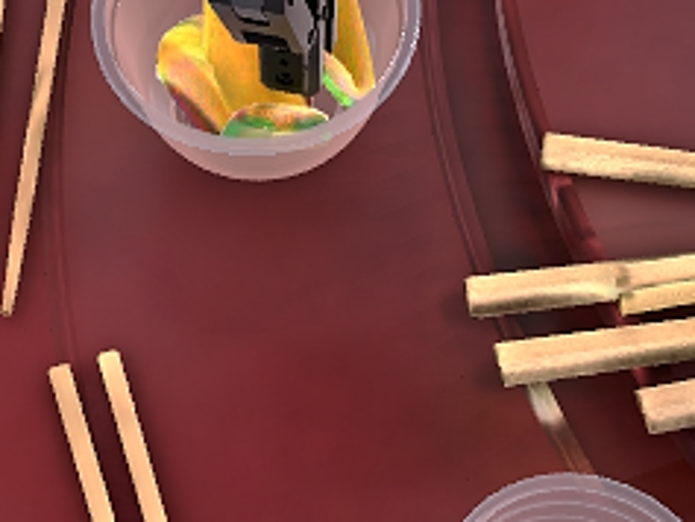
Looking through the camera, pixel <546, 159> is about 56.2 cm away.
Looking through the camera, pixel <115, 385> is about 54.9 cm away.
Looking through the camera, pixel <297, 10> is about 48.2 cm away.
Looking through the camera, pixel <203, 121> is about 58.4 cm away.
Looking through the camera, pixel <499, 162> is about 61.5 cm away.
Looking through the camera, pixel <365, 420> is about 54.7 cm away.
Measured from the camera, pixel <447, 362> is 56.1 cm away.
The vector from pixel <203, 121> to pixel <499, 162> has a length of 11.7 cm.
